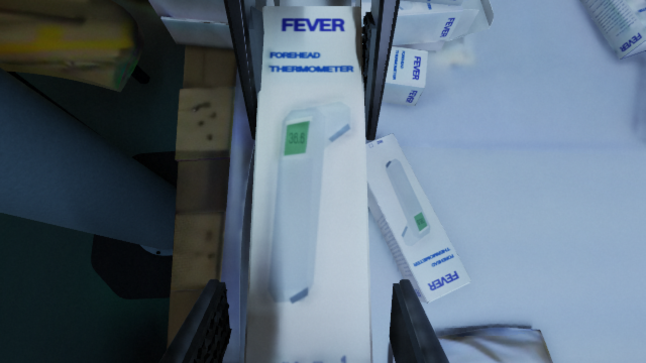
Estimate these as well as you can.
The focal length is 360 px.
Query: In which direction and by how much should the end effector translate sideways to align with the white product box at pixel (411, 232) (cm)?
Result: 8.5 cm to the right
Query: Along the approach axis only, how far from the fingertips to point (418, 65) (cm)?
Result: 28.7 cm
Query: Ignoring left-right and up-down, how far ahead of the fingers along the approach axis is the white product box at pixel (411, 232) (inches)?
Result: 7.1 in
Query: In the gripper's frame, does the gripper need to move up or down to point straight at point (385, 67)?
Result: up
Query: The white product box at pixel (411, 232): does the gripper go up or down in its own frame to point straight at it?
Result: down
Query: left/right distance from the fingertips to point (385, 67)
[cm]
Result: 3.0 cm to the right
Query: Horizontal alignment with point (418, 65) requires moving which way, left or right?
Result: right
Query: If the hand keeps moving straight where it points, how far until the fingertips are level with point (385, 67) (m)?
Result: 0.039 m
